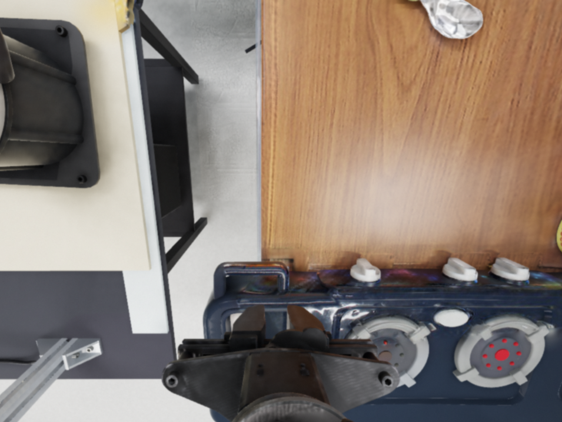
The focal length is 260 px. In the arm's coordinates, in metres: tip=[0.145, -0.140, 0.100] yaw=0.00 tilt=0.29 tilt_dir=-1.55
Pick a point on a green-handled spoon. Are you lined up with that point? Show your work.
Green-handled spoon: pixel (463, 13)
Going straight down, the gripper lands at: (271, 264)
Error right in the picture ≈ 0.151 m
Error up in the picture ≈ 0.218 m
Picture right, in the arm's axes = (cos(yaw), sin(yaw)) = (cos(0.00), sin(0.00)) = (1.000, 0.000)
Picture up, in the arm's axes = (-sin(yaw), cos(yaw)) = (0.000, 1.000)
Move = error right · picture right + error up · picture up = 0.151 · (1.000, 0.000) + 0.218 · (0.000, 1.000) = (0.151, 0.218) m
New position = tip + move = (0.145, -0.140) + (0.151, 0.218) = (0.296, 0.078) m
Length of the move = √(0.151² + 0.218²) = 0.265 m
Lined up (within 0.02 m)? 0.265 ≥ 0.02, so no
